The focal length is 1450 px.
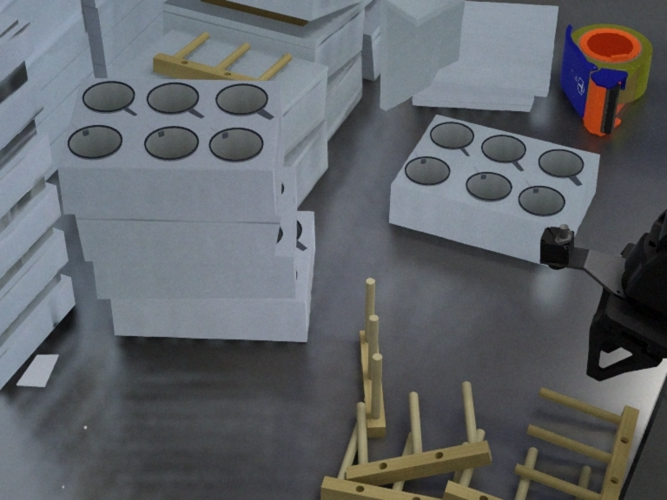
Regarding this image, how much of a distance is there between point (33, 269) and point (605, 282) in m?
0.579

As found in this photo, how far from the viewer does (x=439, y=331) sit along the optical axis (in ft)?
5.010

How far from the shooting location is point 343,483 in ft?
4.418

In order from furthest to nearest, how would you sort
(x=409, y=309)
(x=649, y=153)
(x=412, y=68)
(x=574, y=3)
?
(x=574, y=3)
(x=649, y=153)
(x=412, y=68)
(x=409, y=309)

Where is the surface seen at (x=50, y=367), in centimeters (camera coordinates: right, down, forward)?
(-29.0, 12.1, 148.3)

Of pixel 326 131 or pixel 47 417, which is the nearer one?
pixel 47 417

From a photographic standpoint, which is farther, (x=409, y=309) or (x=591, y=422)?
(x=409, y=309)

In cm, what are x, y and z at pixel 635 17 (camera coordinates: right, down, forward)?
(41.6, -32.0, 199.4)

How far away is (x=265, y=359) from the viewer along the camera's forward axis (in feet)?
4.905

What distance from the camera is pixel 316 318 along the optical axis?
154.2 centimetres

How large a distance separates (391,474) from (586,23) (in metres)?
0.873

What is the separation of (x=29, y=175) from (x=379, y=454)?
43.3cm

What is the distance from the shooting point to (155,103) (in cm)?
144.5

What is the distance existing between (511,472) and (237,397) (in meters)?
0.284

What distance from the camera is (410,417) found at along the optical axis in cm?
139.4

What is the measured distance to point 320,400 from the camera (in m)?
1.452

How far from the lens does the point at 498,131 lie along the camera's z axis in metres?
1.696
